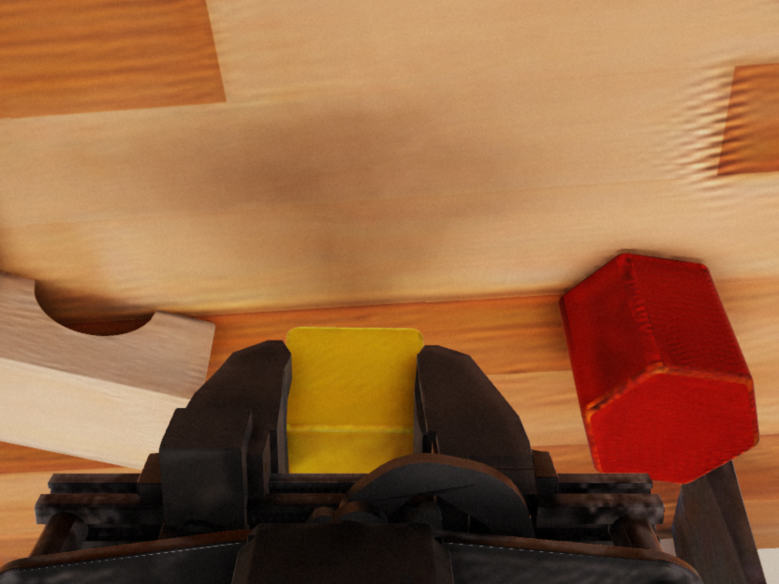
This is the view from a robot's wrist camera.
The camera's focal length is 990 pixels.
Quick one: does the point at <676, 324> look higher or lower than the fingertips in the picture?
In the picture, the point at <676, 324> appears higher than the fingertips.
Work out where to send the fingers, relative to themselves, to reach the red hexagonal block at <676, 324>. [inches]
The move is 2.9 in right, 0.2 in up and 0.9 in forward.
